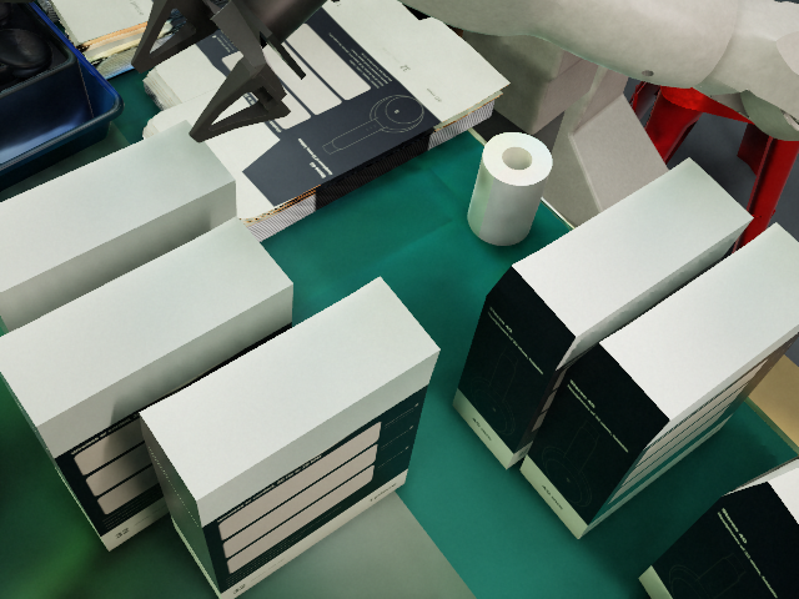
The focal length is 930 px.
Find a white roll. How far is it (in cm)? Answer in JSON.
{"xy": [501, 212], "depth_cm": 113.4}
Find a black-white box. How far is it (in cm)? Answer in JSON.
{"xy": [599, 419], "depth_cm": 82.6}
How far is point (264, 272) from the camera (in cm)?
77.7
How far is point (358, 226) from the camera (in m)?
1.189
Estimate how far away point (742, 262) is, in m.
0.821
